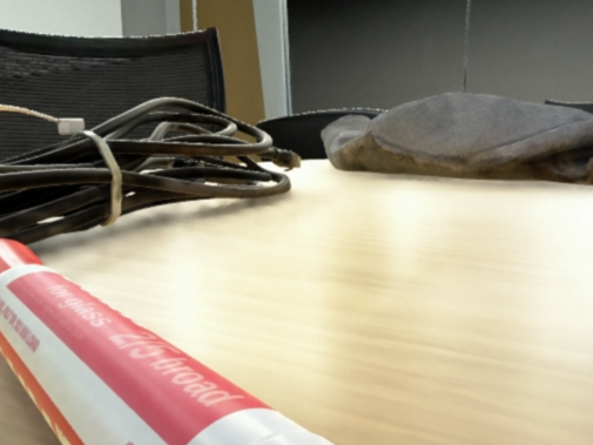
In this picture, how far from the camera is the spot at <493, 121>?
A. 607 mm B. 357 mm
B
So how far away from us is the grey sweatshirt near <357, 143> in this picture?
A. 247 mm B. 90 mm C. 409 mm D. 149 mm
C
which one is more distant the spot at <159, 250> or the spot at <428, 160>
A. the spot at <428, 160> B. the spot at <159, 250>
A
In this image, which is closer: the spot at <572, 156> or the spot at <109, 213>?
A. the spot at <109, 213> B. the spot at <572, 156>
A
Tell me the distance from the viewpoint to the spot at <471, 175>.
A. 1660 mm B. 999 mm C. 362 mm D. 601 mm
C
How far does the camera sit from the spot at <143, 63>?
A. 1045 mm B. 688 mm
A
